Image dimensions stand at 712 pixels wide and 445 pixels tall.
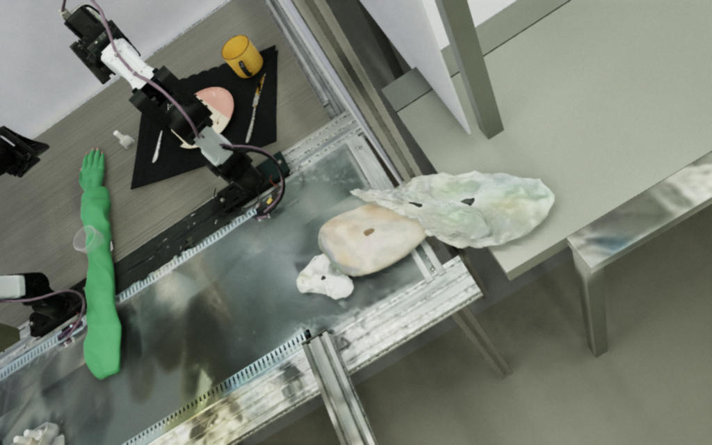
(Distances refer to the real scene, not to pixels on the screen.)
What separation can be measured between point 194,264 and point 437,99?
71.4 cm

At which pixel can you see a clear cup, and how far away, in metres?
(82, 237), 1.519 metres

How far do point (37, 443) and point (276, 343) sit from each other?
2.076 feet

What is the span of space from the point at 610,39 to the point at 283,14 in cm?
99.6

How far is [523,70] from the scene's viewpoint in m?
1.281

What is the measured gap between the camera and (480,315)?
6.090 feet

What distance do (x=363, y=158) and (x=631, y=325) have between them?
0.971 m

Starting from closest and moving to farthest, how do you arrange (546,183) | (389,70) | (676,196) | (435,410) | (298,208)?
(676,196) < (546,183) < (298,208) < (435,410) < (389,70)

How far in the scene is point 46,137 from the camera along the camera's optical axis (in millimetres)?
1909

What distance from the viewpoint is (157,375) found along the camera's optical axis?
4.262ft

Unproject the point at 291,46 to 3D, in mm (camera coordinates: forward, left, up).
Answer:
(1663, 189, 515)

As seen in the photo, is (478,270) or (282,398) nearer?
(282,398)

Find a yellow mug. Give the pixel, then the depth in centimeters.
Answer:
[237,50], 164.2 centimeters

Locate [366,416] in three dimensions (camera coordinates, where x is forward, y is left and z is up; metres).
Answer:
(1.060, -0.019, -0.362)

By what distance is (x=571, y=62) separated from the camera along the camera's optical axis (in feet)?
4.070

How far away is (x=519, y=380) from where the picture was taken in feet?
5.649

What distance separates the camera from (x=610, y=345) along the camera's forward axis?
1.670m

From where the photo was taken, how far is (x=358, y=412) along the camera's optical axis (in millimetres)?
1048

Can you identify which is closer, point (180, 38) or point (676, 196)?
point (676, 196)
